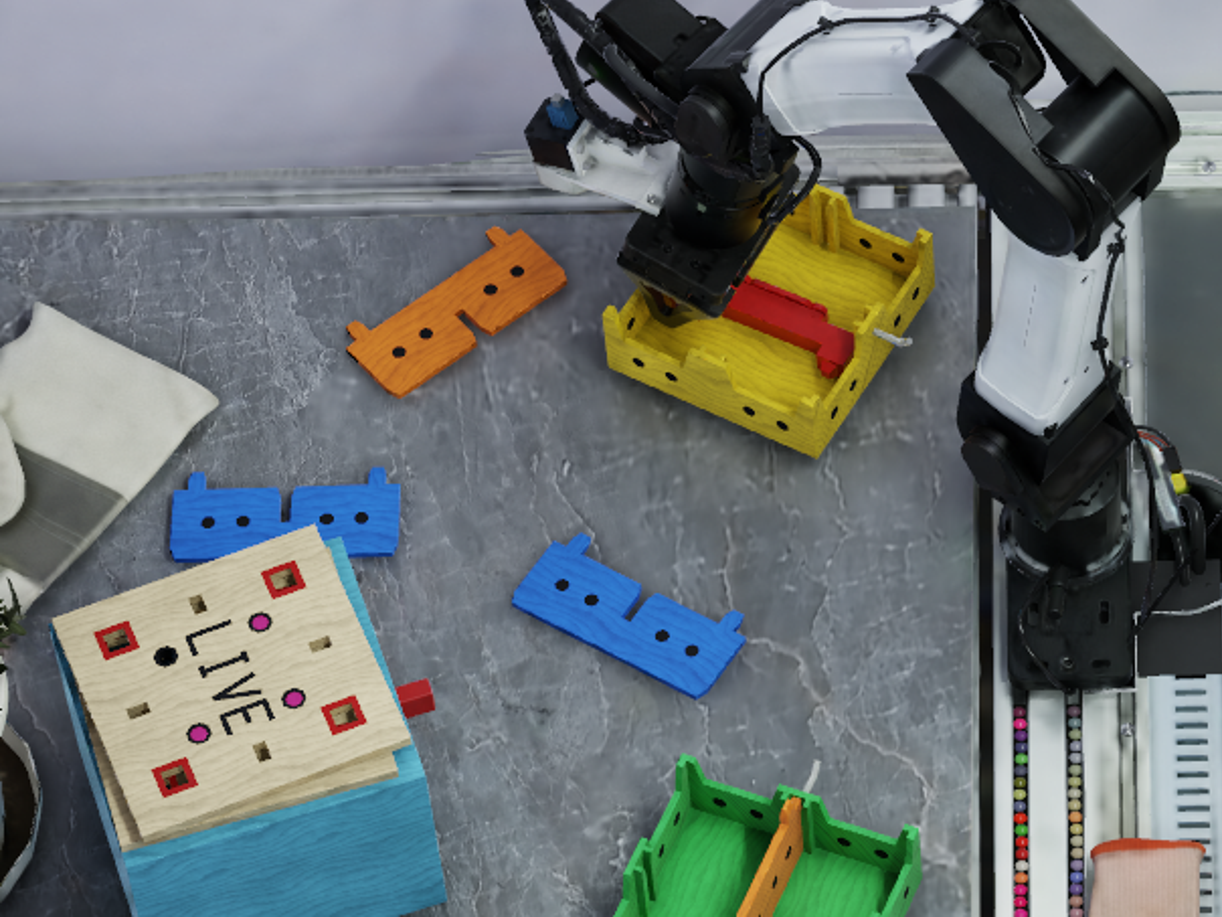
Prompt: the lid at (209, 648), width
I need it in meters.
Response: 0.15 m

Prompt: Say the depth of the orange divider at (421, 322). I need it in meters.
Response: 3.93 m

